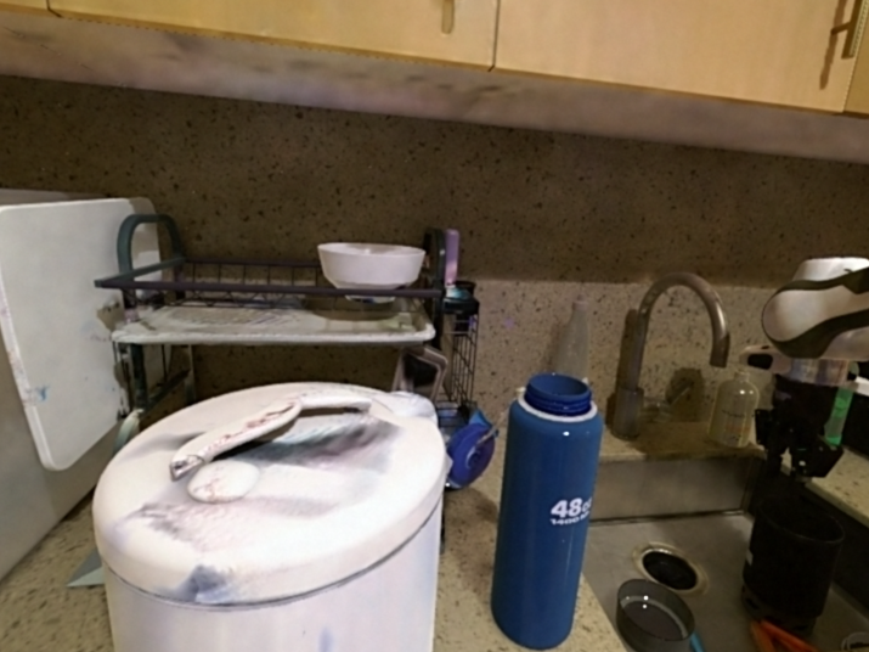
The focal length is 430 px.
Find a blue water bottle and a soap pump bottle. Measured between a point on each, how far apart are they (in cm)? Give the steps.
Blue water bottle: at (548, 430), depth: about 39.5 cm
Soap pump bottle: at (734, 408), depth: about 88.4 cm
Gap in the image plane: about 49.3 cm
Depth gap = 88.4 - 39.5 = 48.9 cm
Straight-line distance = sqrt(gap in the image plane^2 + depth gap^2) = sqrt(49.3^2 + 48.9^2) = 69.4 cm
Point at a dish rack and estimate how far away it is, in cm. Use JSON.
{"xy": [371, 327], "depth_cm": 64.2}
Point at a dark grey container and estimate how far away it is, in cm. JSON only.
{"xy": [665, 630], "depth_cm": 63.9}
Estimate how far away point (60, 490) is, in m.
0.58
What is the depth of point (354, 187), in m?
0.76
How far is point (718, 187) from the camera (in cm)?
88.1
